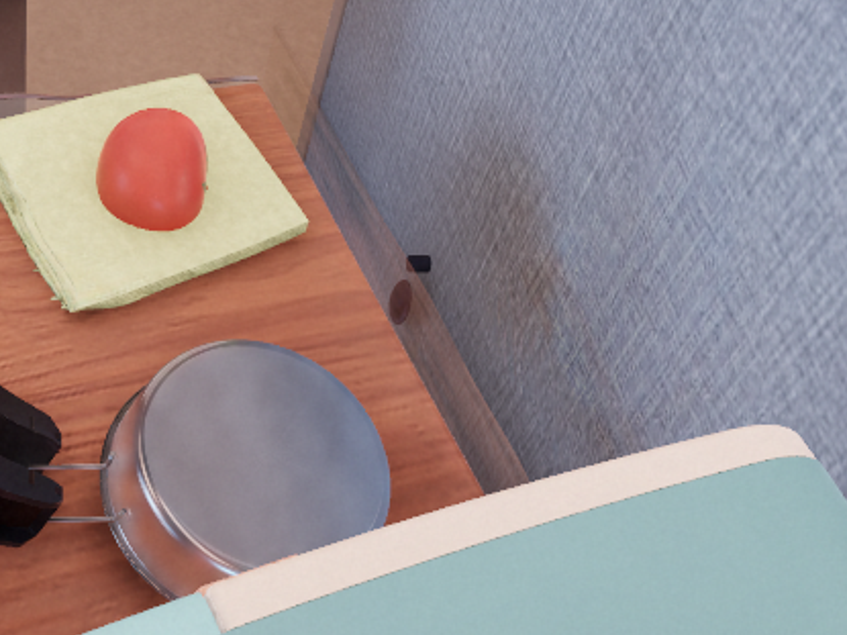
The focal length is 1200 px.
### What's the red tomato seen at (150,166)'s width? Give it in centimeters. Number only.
4.4

